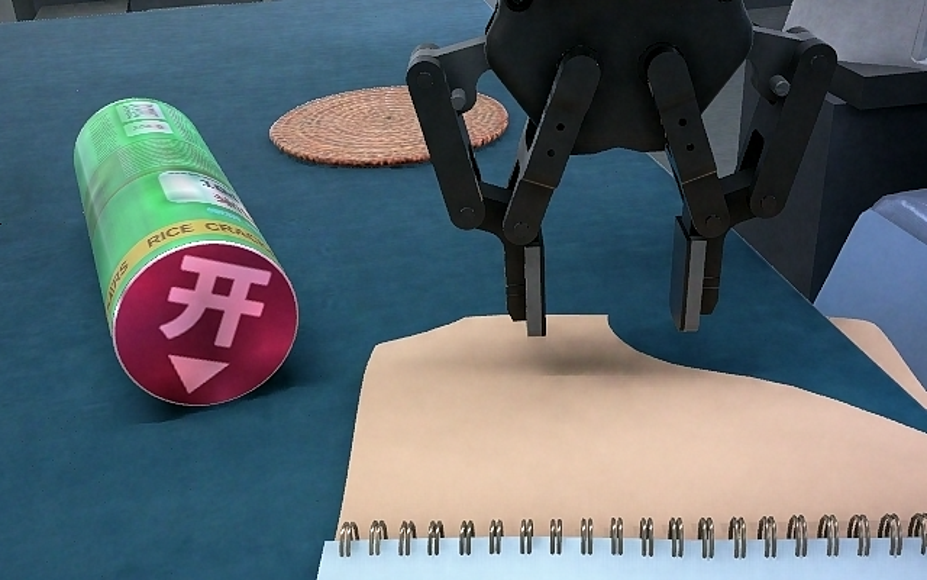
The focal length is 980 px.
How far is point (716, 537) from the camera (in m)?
0.281
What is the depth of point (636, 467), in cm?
31.2
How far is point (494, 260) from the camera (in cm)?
46.1
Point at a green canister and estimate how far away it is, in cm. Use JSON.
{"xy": [226, 322], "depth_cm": 34.9}
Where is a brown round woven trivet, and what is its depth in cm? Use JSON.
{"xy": [348, 126], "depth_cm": 63.1}
